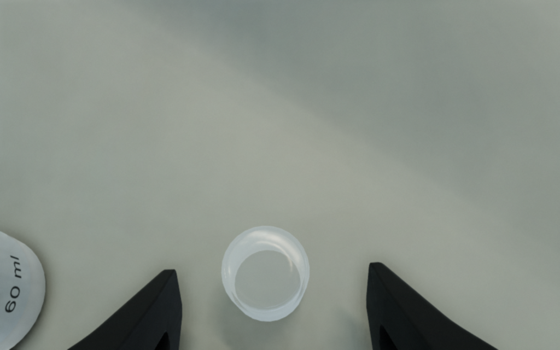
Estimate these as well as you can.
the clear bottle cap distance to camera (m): 0.111
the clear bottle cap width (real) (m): 0.022
